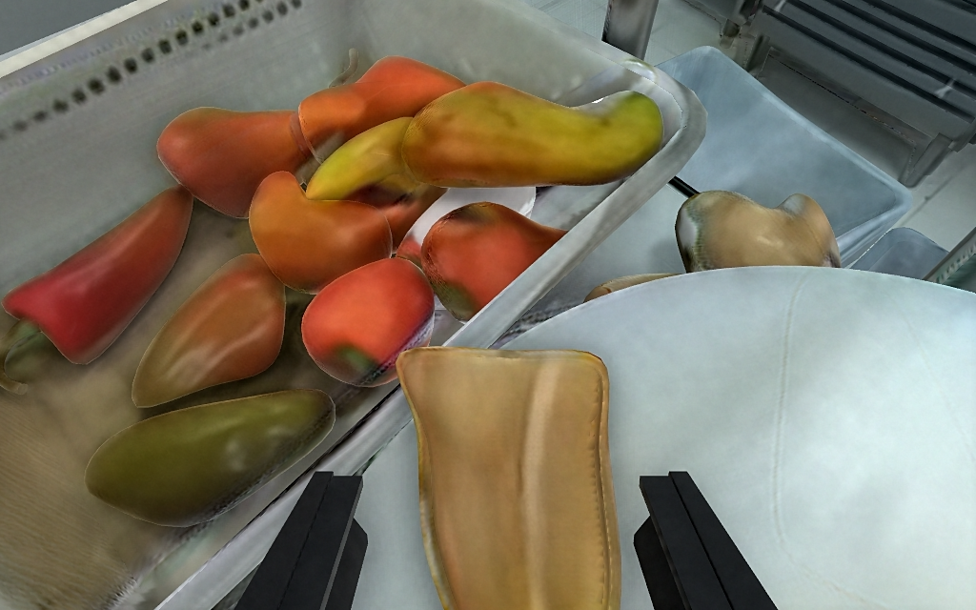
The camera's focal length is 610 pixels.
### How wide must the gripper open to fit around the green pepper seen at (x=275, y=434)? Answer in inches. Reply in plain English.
The real width of the green pepper seen at (x=275, y=434) is roughly 1.9 inches.

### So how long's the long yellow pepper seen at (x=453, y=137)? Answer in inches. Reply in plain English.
At full length, the long yellow pepper seen at (x=453, y=137) measures close to 5.0 inches.

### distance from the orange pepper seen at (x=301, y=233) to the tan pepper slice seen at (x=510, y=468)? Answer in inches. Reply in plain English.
The direct distance between the orange pepper seen at (x=301, y=233) and the tan pepper slice seen at (x=510, y=468) works out to 7.2 inches.

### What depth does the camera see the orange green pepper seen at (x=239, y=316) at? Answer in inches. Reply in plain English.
In this image, the depth of the orange green pepper seen at (x=239, y=316) is roughly 12.3 inches.

